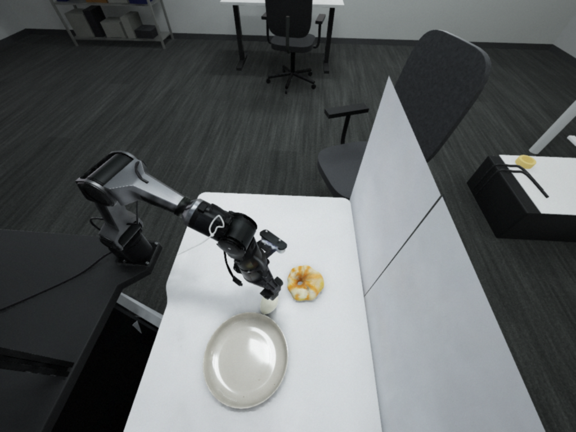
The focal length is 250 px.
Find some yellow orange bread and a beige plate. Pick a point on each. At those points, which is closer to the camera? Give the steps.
Yellow orange bread: at (309, 289), depth ≈ 70.6 cm
Beige plate: at (245, 373), depth ≈ 61.0 cm
Compare the depths: 61.0 < 70.6
Answer: beige plate
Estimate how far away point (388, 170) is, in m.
0.591
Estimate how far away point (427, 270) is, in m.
0.403
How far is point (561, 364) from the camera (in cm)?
128.3
